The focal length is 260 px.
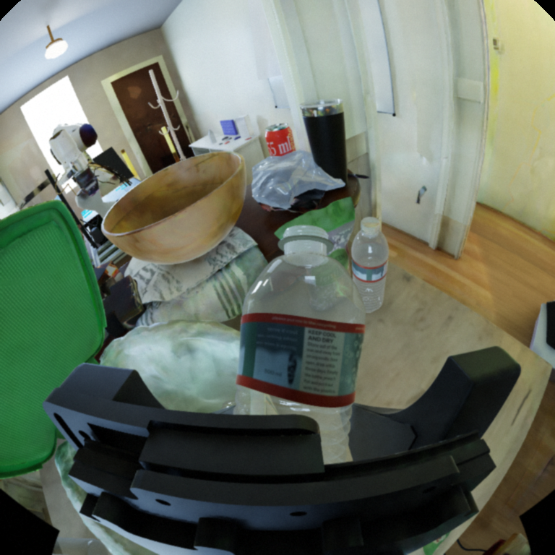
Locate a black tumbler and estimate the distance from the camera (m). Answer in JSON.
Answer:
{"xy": [324, 148], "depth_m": 0.458}

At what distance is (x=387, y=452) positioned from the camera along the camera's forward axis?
75 millimetres

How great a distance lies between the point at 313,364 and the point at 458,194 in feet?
5.60

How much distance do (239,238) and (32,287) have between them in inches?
13.25

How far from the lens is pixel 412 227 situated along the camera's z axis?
5.837ft

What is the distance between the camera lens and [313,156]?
496 mm

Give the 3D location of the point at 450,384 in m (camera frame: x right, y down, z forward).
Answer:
(0.041, 0.025, 0.048)

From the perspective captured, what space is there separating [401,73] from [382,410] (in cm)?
169.5

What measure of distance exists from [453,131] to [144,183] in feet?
4.99

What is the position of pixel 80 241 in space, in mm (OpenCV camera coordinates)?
(-196, -36, 206)

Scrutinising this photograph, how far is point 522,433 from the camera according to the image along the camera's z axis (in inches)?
9.15

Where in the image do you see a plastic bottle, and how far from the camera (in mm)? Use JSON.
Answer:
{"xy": [278, 332], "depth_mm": 119}

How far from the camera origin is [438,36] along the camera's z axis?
722 mm

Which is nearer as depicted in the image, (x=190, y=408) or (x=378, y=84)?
(x=190, y=408)

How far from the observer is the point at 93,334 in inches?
9.79

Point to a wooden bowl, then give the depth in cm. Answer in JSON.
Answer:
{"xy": [214, 201], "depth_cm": 33.5}

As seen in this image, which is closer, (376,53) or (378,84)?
(376,53)

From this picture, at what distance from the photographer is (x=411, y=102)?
1144 millimetres

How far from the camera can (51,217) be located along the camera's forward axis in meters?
0.17

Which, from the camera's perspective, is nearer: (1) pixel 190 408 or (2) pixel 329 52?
(1) pixel 190 408
